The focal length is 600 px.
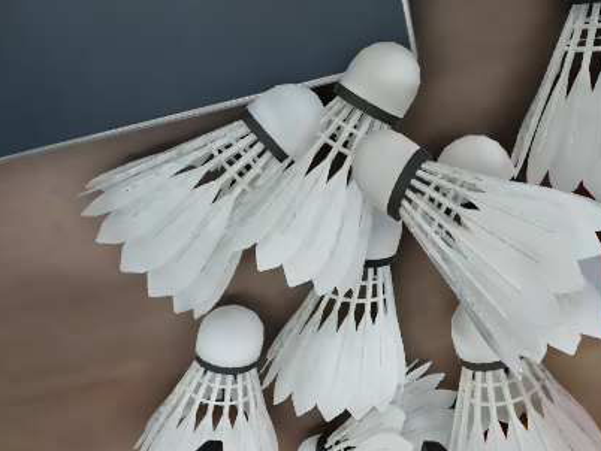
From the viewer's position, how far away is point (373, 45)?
0.18 metres

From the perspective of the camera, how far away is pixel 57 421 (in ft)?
0.99

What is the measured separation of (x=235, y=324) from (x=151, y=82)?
0.311 feet

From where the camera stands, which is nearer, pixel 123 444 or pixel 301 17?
pixel 301 17

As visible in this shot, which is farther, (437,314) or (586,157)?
(437,314)

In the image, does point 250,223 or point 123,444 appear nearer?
point 250,223

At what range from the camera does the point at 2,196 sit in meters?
0.24

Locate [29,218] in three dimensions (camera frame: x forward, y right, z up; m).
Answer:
(0.242, -0.106, 0.003)

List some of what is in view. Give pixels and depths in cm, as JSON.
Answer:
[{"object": "white shuttlecock", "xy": [238, 353], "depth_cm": 23.5}]

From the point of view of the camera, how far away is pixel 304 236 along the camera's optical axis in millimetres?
189

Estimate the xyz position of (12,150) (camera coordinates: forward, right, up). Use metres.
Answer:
(0.213, -0.098, 0.026)

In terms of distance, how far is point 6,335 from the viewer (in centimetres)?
27.4

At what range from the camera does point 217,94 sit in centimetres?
19.7

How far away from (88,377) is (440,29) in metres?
0.22

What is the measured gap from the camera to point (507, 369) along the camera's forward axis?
0.871 ft

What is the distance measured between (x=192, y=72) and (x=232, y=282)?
3.62 inches

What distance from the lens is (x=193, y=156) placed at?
197mm
